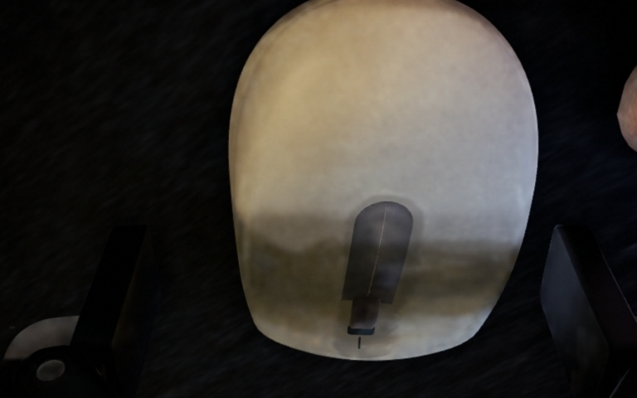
Is the white computer mouse at (435, 200) or is the point at (181, 226) the farther one from the camera? Answer in a sentence. The more distant is the point at (181, 226).
If you measured straight from the point at (353, 346) to the point at (27, 268) with a ruler, what would you get (meters)? Tell me briefly. Around 0.085 m.
closest to cam between the point at (27, 268) and the point at (313, 90)? Tell me briefly. The point at (313, 90), by the look of it.
